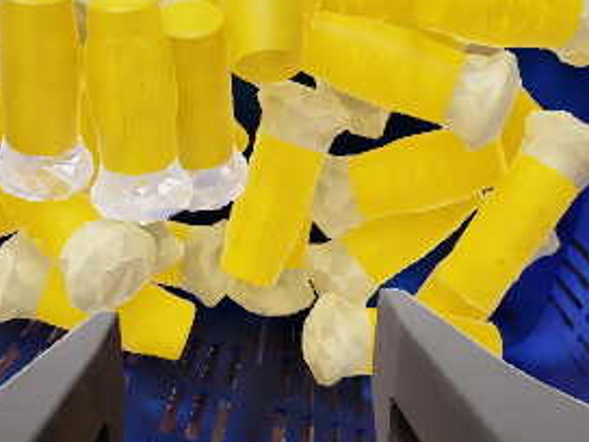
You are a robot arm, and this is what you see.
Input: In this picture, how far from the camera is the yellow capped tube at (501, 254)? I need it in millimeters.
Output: 254mm
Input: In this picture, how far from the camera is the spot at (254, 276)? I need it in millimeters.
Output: 263mm
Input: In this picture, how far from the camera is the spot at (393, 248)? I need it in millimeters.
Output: 277mm
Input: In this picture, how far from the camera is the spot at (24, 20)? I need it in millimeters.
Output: 214mm
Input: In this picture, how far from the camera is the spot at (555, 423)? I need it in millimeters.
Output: 72mm
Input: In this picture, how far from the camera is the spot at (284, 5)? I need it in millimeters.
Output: 223mm
